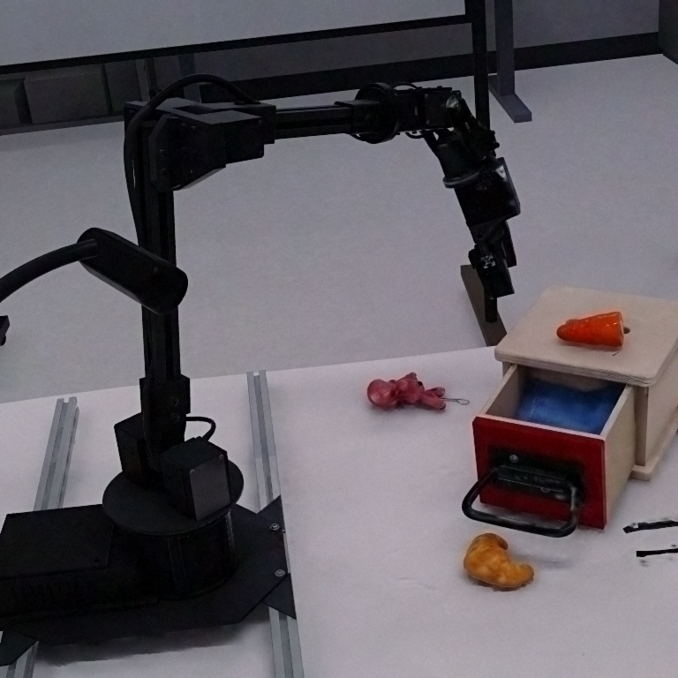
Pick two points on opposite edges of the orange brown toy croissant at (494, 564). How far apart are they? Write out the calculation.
Physical span ≈ 5.3 cm
Edge pixels: (472, 542), (516, 586)
Span in pixels = √((516 - 472)² + (586 - 542)²) = 62 px
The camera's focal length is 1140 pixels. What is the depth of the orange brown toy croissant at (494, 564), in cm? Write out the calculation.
Distance = focal length · physical span / span in pixels = 1140 · 5.3 / 62 = 97.5 cm
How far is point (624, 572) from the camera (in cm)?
92.2
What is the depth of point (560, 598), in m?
0.901
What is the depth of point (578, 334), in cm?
102.9
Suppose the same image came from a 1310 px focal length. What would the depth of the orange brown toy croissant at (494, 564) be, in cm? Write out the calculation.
Distance = focal length · physical span / span in pixels = 1310 · 5.3 / 62 = 112.0 cm
